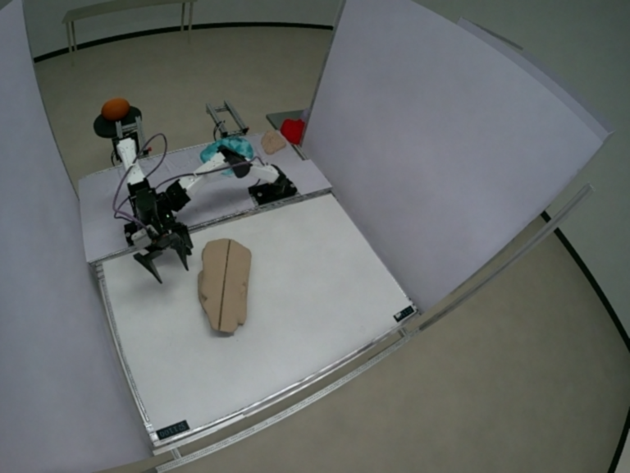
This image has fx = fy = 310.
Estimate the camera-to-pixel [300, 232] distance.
135.7 cm.
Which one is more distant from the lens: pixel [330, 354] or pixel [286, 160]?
Pixel [286, 160].
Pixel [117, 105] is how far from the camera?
151.0 cm.
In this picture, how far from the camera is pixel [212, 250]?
111.5 cm.
